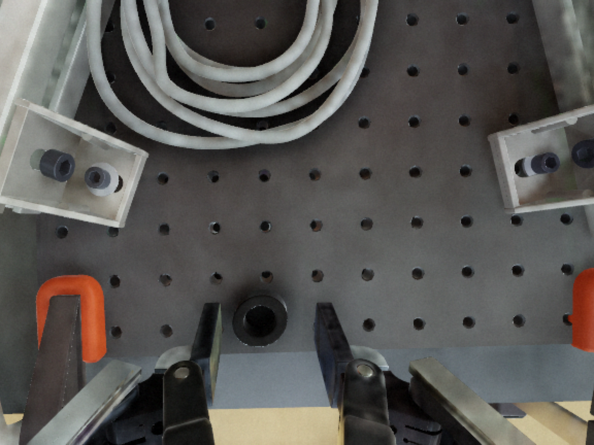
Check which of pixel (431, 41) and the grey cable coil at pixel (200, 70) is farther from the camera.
Pixel (431, 41).

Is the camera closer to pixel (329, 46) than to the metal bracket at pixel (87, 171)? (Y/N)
N.

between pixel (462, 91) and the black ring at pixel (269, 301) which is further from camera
Pixel (462, 91).

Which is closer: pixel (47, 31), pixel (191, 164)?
Pixel (47, 31).

